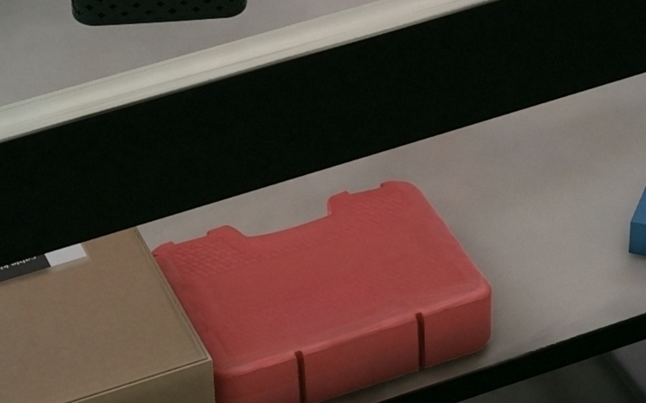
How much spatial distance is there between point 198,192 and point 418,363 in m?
0.373

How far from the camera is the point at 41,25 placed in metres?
2.620

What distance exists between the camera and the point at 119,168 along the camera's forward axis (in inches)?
72.54

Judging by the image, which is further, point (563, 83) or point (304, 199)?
point (304, 199)

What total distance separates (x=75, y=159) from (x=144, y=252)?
33.5 centimetres

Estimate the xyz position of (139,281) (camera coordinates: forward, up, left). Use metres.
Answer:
(2.112, -0.073, 0.167)

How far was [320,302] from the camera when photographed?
214.9 cm

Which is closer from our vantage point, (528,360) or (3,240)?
(3,240)

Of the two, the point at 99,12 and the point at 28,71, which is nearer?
the point at 99,12

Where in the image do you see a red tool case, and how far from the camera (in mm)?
(390,320), 2124 mm

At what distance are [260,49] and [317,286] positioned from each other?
36.8 cm

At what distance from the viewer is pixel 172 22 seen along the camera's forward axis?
2.615m

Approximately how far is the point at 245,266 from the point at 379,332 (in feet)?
0.509

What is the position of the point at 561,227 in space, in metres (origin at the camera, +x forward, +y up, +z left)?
(2.324, -0.026, -0.238)

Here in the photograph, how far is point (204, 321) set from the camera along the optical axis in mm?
2133

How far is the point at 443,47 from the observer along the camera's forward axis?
1.908 meters

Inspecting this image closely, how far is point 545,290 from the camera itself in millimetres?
2253

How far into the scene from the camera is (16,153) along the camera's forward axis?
5.876 ft
